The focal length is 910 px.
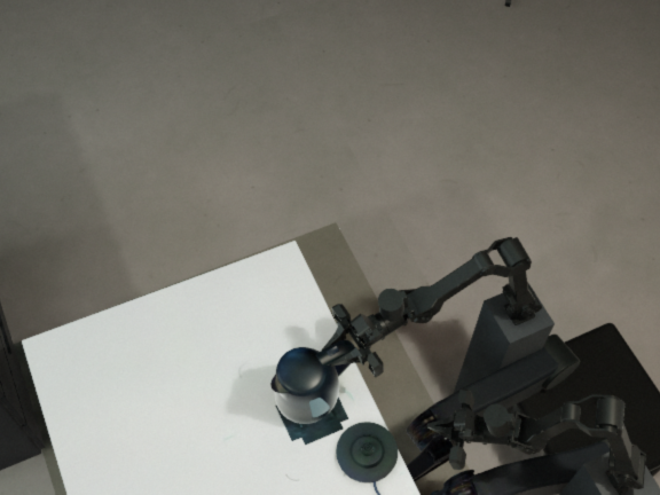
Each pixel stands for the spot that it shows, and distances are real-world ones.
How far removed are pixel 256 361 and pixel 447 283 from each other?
0.572 meters

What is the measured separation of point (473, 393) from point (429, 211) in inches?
44.65

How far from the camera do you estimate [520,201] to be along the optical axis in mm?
3534

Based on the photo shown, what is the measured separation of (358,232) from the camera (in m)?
3.454

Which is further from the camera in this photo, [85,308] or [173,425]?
[85,308]

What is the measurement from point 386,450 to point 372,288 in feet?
3.818

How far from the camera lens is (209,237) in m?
3.434

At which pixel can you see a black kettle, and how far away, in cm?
(297,390), 205.3 cm

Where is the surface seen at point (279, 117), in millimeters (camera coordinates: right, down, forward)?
(-209, -534, 3736)

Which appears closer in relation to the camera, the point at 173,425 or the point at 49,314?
the point at 173,425

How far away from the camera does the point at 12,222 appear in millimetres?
3460

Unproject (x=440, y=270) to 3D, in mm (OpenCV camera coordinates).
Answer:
(412, 87, 3369)

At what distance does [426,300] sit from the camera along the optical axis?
2108mm

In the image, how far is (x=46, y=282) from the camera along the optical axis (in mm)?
3330

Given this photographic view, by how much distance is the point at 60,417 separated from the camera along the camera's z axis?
2276 millimetres

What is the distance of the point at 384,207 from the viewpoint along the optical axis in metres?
3.511

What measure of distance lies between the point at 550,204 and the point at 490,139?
0.379 m

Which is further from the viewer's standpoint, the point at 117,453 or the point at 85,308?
the point at 85,308
